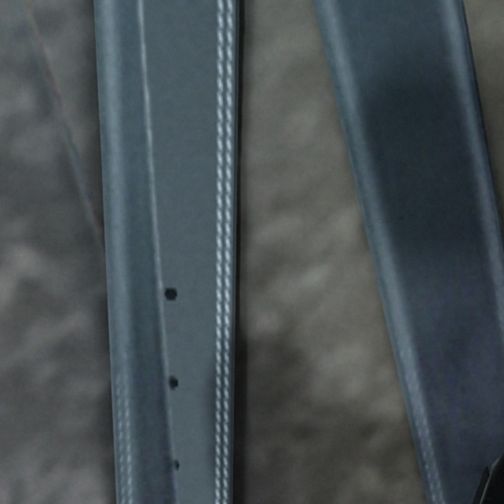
sideways and up-down end effector shift to the surface at 330,122 (inches; positive means left and down): -0.9, -1.9
hand-cam up/down offset from the gripper axis to the surface at 373,226 (inches; count down as positive): -0.9
the surface at 373,226 sideways distance from gripper (inches; positive means left): -1.4
remaining stroke from the gripper tips to the surface at 330,122 (inches): 3.4
the surface at 373,226 ahead of fingertips along the tool axis (inches): 3.3
